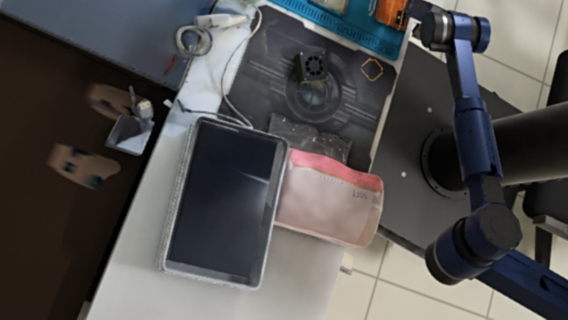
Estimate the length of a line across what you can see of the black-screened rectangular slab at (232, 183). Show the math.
Actual span ≈ 27.4 cm
Edge pixels: (209, 281), (246, 127)
Span in pixels = √((246 − 209)² + (281 − 127)²) = 158 px
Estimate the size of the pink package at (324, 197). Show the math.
Actual span ≈ 19.6 cm
Edge pixels: (281, 185), (380, 213)
Span in pixels = √((380 − 281)² + (213 − 185)²) = 103 px
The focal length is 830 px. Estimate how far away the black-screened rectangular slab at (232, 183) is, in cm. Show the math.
Depth = focal length × actual span ÷ span in pixels = 830 × 27.4 ÷ 158 = 143.9 cm
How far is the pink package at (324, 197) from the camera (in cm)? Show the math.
Depth = focal length × actual span ÷ span in pixels = 830 × 19.6 ÷ 103 = 157.9 cm
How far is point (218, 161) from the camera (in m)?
1.453
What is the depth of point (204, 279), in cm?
139.4
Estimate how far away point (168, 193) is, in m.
1.483
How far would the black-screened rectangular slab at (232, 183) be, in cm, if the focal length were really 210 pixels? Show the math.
Depth = focal length × actual span ÷ span in pixels = 210 × 27.4 ÷ 158 = 36.4 cm
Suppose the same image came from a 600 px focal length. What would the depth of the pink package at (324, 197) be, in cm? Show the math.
Depth = focal length × actual span ÷ span in pixels = 600 × 19.6 ÷ 103 = 114.2 cm
